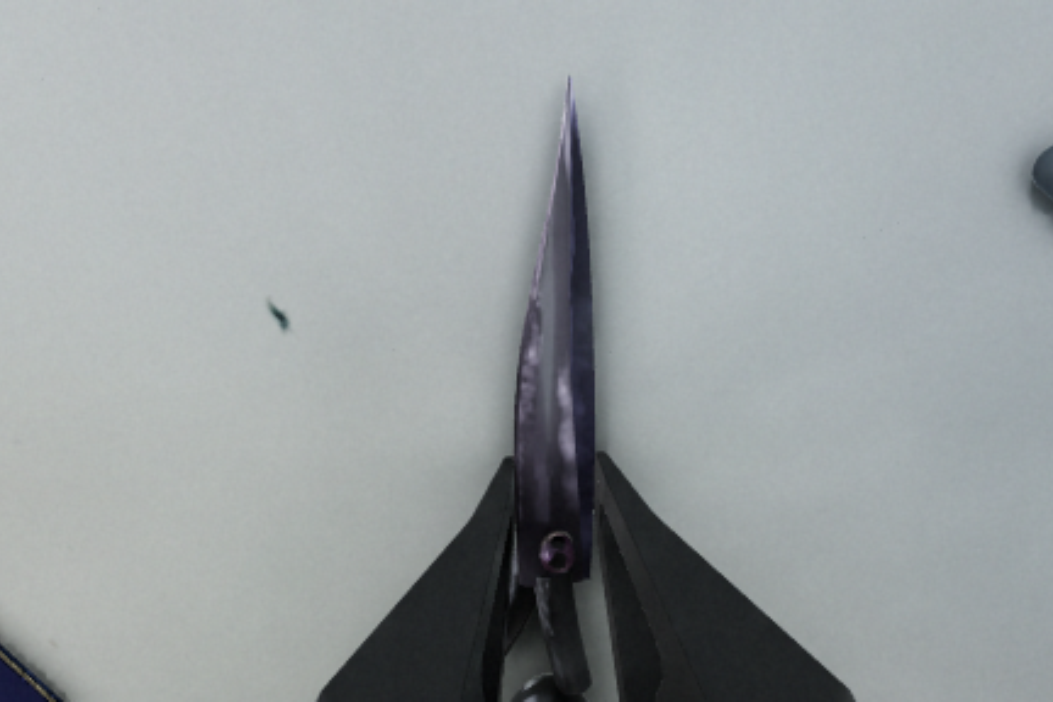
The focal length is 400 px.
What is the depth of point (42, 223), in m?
0.119
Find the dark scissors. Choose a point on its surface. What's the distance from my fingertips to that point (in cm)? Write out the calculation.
Where the fingertips would meet: pixel (554, 470), depth ≈ 12.5 cm
Dark scissors: pixel (566, 439), depth ≈ 11.9 cm
Forward = object depth - fingertip depth = 11.9 - 12.5 = -0.6 cm
Right of the fingertips ≈ 0.4 cm
Down from the fingertips ≈ -1.0 cm
Straight-line distance = √(forward² + right² + down²) = √((-0.6)² + 0.4² + (-1.0)²) = 1.2 cm
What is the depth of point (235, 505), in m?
0.132
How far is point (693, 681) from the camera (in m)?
0.053
